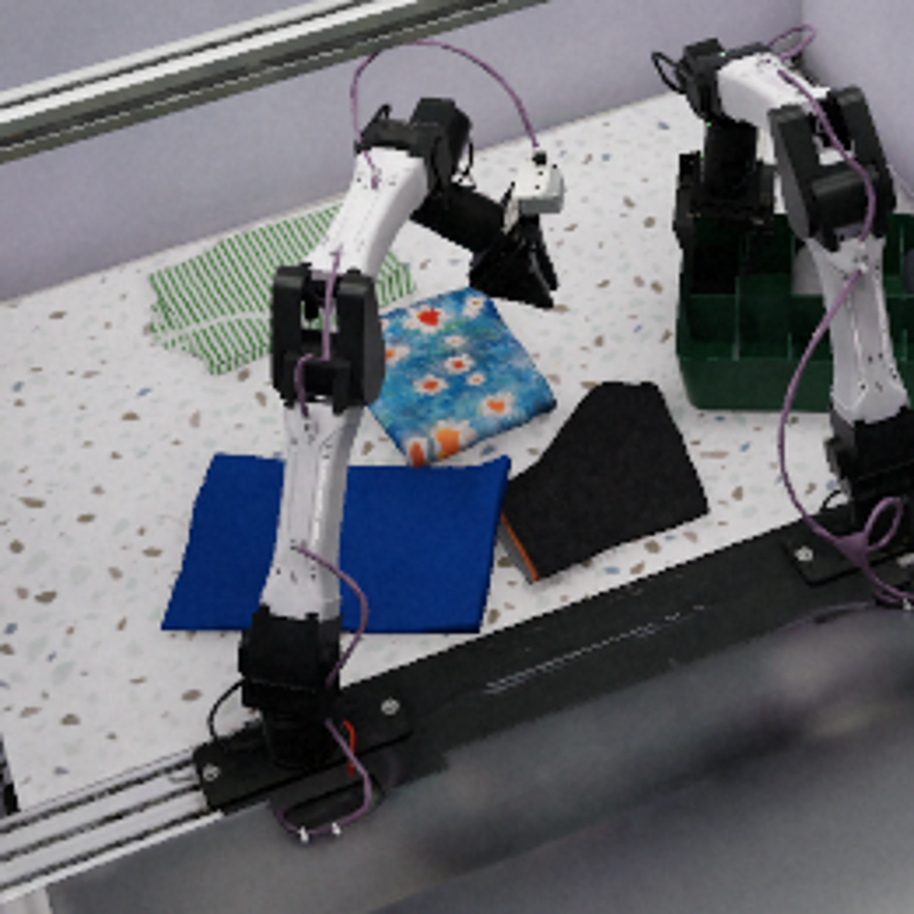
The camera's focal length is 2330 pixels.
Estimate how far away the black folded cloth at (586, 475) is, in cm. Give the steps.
Actual size ≈ 20.9 cm
Edges: (501, 510), (682, 437)
Size in the image = √((682 - 501)² + (510 - 437)²) = 195 px
Depth = focal length · actual size / size in the image = 2330 · 20.9 / 195 = 249.7 cm
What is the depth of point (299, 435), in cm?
212.0
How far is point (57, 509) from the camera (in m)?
2.455
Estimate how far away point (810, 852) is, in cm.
206.3
